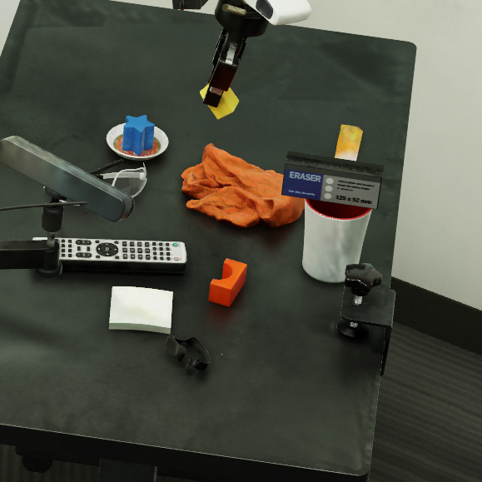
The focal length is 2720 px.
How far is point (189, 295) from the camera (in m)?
3.523
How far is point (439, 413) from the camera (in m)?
4.666
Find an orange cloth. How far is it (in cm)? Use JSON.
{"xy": [246, 203], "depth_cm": 367.9}
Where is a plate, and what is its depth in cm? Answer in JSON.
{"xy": [117, 132], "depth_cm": 380.1}
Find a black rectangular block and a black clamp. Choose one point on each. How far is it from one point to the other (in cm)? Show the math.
Black rectangular block: pixel (354, 189), depth ≈ 351.5 cm
Black clamp: pixel (365, 304), depth ≈ 346.8 cm
Difference in the image plane ≈ 14.6 cm
Depth difference = 351.5 - 346.8 = 4.7 cm
Total distance = √(difference in the image plane² + depth difference²) = √(14.6² + 4.7²) = 15.3 cm
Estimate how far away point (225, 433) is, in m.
3.301
